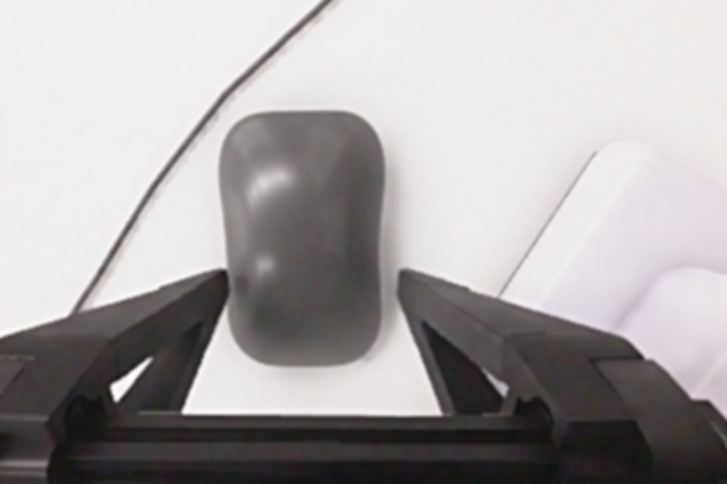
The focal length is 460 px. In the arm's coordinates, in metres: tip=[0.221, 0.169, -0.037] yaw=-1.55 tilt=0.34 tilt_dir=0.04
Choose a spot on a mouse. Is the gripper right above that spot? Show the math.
Mouse: pixel (278, 191)
Where the gripper would land: (310, 257)
Error right in the picture ≈ -0.010 m
Error up in the picture ≈ 0.031 m
Picture right, in the arm's axes = (cos(yaw), sin(yaw)) = (cos(-1.55), sin(-1.55)) = (0.021, -1.000)
Picture up, in the arm's axes = (-sin(yaw), cos(yaw)) = (1.000, 0.021)
Move = error right × picture right + error up × picture up = -0.010 × (0.021, -1.000) + 0.031 × (1.000, 0.021) = (0.031, 0.011) m
Goal = tip + move = (0.221, 0.169) + (0.031, 0.011) = (0.252, 0.180) m
Distance to move = √(0.031² + 0.011²) = 0.033 m
Lined up (within 0.02 m)? 0.033 ≥ 0.02, so no
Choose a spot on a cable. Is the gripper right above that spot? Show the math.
Cable: pixel (207, 115)
Where the gripper would land: (310, 257)
Error right in the picture ≈ -0.041 m
Error up in the picture ≈ 0.059 m
Picture right, in the arm's axes = (cos(yaw), sin(yaw)) = (cos(-1.55), sin(-1.55)) = (0.021, -1.000)
Picture up, in the arm's axes = (-sin(yaw), cos(yaw)) = (1.000, 0.021)
Move = error right × picture right + error up × picture up = -0.041 × (0.021, -1.000) + 0.059 × (1.000, 0.021) = (0.058, 0.042) m
Goal = tip + move = (0.221, 0.169) + (0.058, 0.042) = (0.279, 0.211) m
Distance to move = √(0.058² + 0.042²) = 0.072 m
Lined up (within 0.02 m)? 0.072 ≥ 0.02, so no
